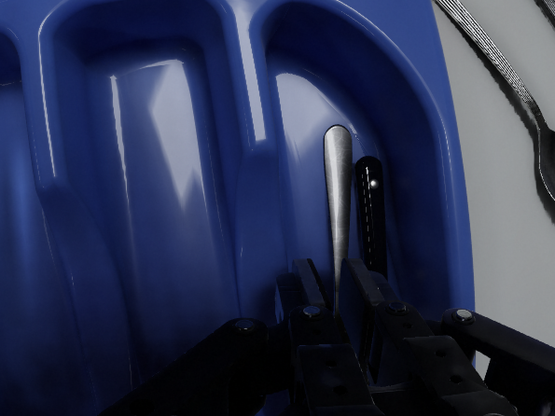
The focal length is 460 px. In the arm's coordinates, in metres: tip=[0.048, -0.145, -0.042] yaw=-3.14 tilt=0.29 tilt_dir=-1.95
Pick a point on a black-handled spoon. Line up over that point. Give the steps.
Black-handled spoon: at (370, 167)
Going straight down, the gripper lands at: (308, 274)
Gap right in the picture ≈ 0.025 m
Gap up in the picture ≈ 0.045 m
Picture right, in the arm's axes = (cos(yaw), sin(yaw)) = (cos(-3.14), sin(-3.14)) = (-1.000, -0.002)
Picture up, in the arm's axes = (-sin(yaw), cos(yaw)) = (0.002, -1.000)
Move = gap right · picture right + gap up · picture up = 0.025 · (-1.000, -0.002) + 0.045 · (0.002, -1.000) = (-0.025, -0.045) m
Goal = tip + move = (0.048, -0.145) + (-0.025, -0.045) = (0.023, -0.190) m
Length of the move = √((-0.025)² + (-0.045)²) = 0.051 m
Lined up already (within 0.02 m)? 0.051 ≥ 0.02, so no
